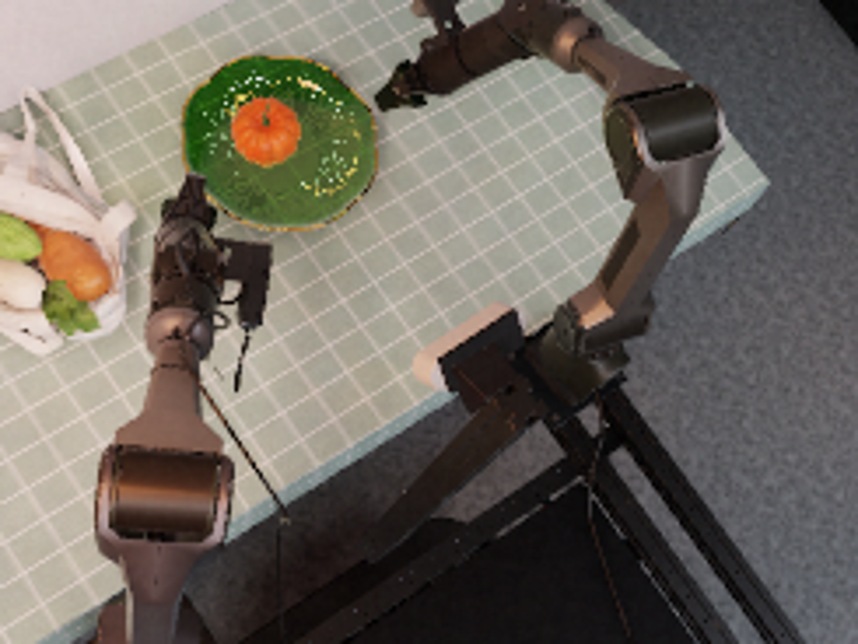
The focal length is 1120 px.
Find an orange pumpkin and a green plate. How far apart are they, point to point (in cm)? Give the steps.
Orange pumpkin: pixel (260, 120), depth: about 137.8 cm
Green plate: pixel (257, 194), depth: about 139.7 cm
Difference in the image plane: about 8.8 cm
Depth difference = 139.7 - 137.8 = 1.9 cm
Total distance = sqrt(difference in the image plane^2 + depth difference^2) = sqrt(8.8^2 + 1.9^2) = 9.0 cm
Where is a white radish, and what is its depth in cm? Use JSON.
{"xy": [29, 292], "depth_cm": 123.1}
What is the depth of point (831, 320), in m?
2.402
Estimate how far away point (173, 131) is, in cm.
140.8
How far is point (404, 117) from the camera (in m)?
1.481
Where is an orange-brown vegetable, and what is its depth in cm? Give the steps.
Position in the image: (92, 281)
Edge pixels: (44, 241), (107, 289)
Size in pixels = sqrt((107 - 44)^2 + (289 - 241)^2) = 79 px
Physical size: about 9.0 cm
Depth = focal length * physical size / size in pixels = 1120 * 9.0 / 79 = 127.6 cm
